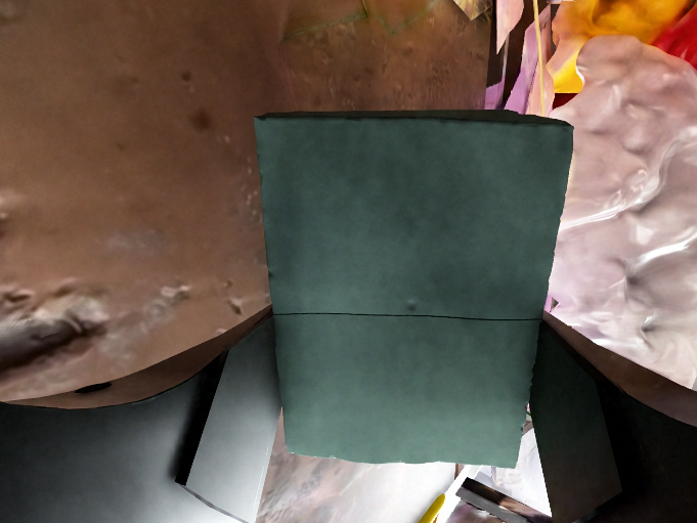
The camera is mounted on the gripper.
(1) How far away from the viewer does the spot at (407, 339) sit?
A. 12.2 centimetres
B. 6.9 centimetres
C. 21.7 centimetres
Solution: A
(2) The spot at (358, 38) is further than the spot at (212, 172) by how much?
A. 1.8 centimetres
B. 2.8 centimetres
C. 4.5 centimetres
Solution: C
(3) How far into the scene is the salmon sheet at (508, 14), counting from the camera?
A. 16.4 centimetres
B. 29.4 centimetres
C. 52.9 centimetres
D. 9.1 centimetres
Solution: B
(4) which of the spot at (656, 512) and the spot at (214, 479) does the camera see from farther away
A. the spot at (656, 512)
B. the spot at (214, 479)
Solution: B
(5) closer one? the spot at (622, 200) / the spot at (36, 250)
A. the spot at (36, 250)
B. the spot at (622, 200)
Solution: A
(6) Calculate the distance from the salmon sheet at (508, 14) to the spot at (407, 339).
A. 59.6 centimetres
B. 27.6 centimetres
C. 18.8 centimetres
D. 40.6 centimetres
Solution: B
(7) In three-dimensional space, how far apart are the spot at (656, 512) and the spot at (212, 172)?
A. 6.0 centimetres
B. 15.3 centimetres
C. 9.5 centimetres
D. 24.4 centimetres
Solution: B
